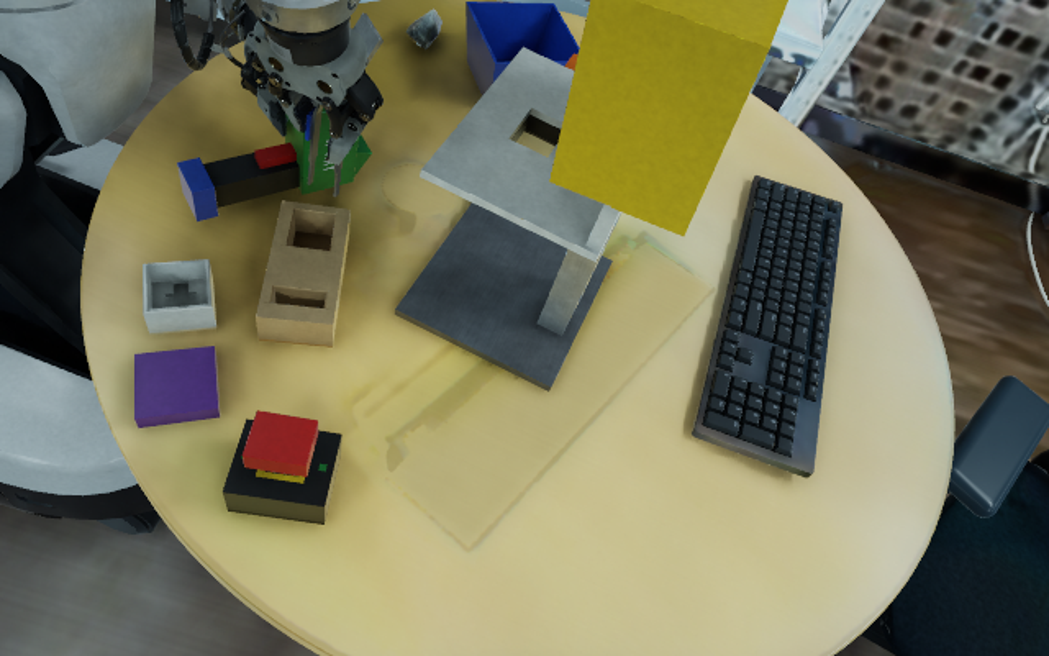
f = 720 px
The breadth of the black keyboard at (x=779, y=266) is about 5.1 inches.
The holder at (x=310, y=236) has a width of 2.9 inches.
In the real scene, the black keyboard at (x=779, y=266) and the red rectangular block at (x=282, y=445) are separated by 24.7 inches, point to point.
